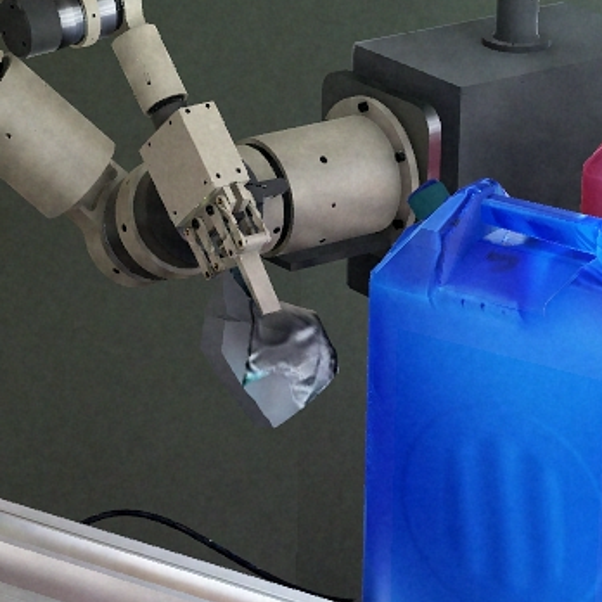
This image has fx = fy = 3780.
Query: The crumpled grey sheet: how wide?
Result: The crumpled grey sheet: about 14 cm.
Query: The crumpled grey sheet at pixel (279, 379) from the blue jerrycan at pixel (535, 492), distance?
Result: Around 27 cm.
